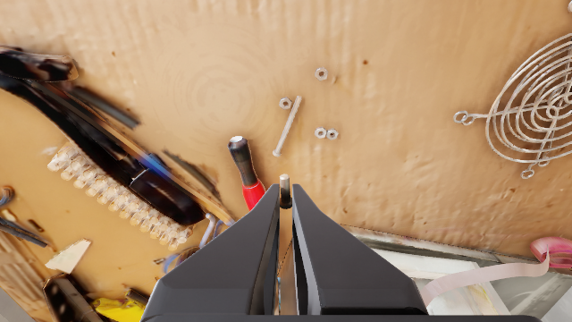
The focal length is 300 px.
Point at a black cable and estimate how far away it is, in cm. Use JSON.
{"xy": [39, 85], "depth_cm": 16.8}
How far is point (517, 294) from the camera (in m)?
0.292
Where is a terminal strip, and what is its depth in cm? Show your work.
Position in the image: (94, 180)
Edges: (56, 154), (186, 239)
Size in the image = √((186 − 56)² + (239 − 154)²) = 155 px
Real size ≈ 10.1 cm
Depth = focal length × real size / size in the image = 300 × 10.1 / 155 = 19.5 cm
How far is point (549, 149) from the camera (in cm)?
19.3
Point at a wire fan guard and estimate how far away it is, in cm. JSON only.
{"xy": [496, 151], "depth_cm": 19.4}
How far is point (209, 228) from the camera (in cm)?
23.5
